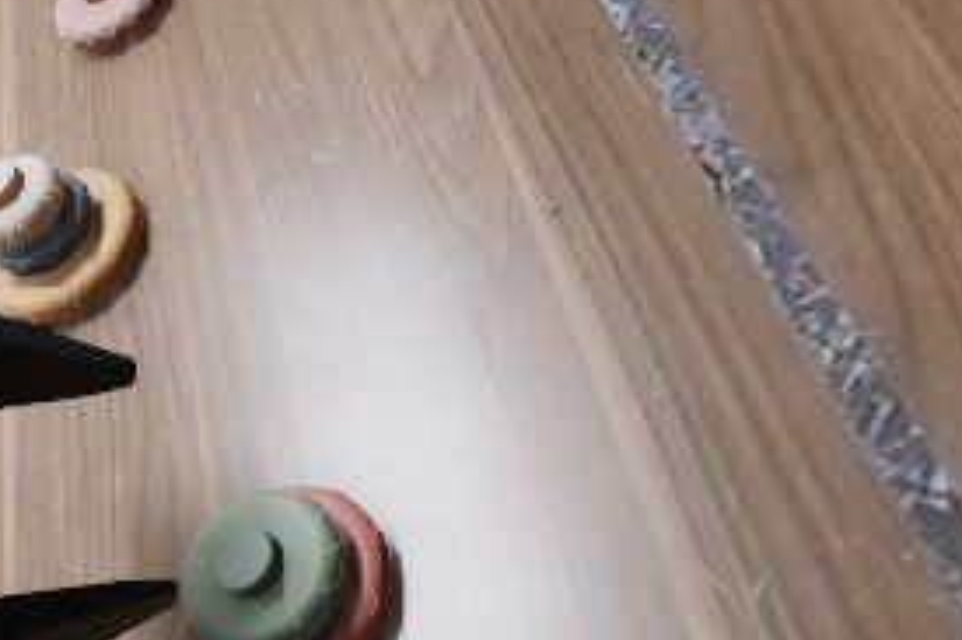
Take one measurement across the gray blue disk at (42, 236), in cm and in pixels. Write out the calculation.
True size ~ 6.0 cm
Opposite edges: (7, 272), (90, 189)
Apparent size = sqrt((90 - 7)**2 + (272 - 189)**2) = 117 px
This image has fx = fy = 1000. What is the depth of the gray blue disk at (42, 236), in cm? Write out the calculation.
Distance from the camera = focal length * true size / apparent size = 1000 * 6.0 / 117 = 51.3 cm
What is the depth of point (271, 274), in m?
0.49
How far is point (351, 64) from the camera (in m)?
0.53
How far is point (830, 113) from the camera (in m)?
0.41
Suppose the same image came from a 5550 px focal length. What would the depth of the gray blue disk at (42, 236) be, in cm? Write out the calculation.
Distance from the camera = focal length * true size / apparent size = 5550 * 6.0 / 117 = 284.6 cm
